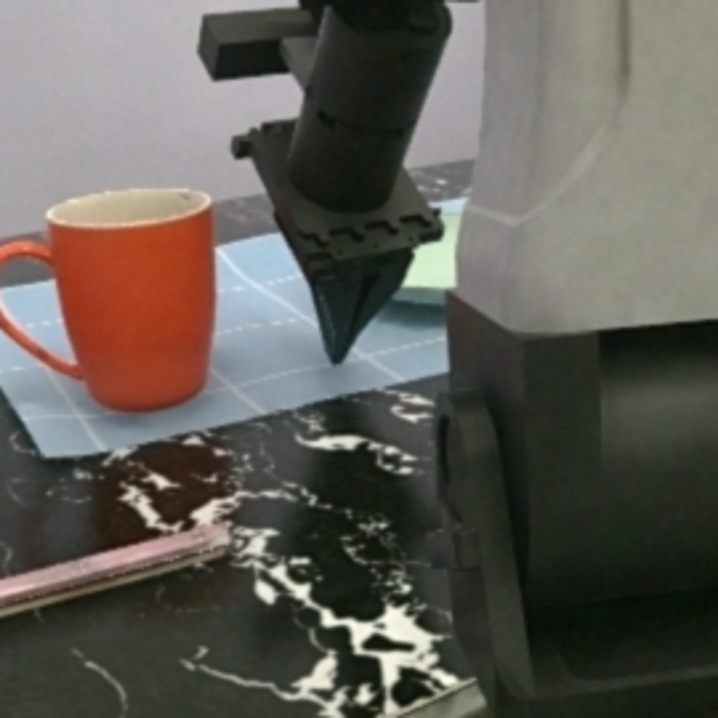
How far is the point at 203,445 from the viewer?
52.2 centimetres

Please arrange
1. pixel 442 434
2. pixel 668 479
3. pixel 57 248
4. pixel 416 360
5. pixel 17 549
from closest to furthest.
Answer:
pixel 668 479 → pixel 442 434 → pixel 17 549 → pixel 57 248 → pixel 416 360

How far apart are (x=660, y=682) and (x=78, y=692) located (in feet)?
0.669

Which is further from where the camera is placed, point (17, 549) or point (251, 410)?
point (251, 410)

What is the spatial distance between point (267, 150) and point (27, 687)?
0.295 m

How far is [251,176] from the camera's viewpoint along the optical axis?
3.505ft

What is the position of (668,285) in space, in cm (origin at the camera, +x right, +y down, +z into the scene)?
(6.0, -1.4, 21.0)

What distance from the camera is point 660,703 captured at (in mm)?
224

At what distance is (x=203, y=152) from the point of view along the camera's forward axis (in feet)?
3.384

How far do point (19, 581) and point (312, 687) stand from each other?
0.121m

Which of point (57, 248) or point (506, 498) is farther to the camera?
point (57, 248)

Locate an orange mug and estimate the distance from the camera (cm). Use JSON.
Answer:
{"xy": [131, 360], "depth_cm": 53.1}

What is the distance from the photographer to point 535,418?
0.685 feet

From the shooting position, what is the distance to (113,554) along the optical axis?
41.4cm

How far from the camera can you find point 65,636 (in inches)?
15.01

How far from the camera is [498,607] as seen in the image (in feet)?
0.723

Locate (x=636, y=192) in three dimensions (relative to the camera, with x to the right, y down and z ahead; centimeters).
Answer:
(5.3, -3.2, 20.5)

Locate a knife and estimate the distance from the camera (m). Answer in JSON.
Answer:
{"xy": [91, 578], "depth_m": 0.404}

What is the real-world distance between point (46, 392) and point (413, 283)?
25.7 cm
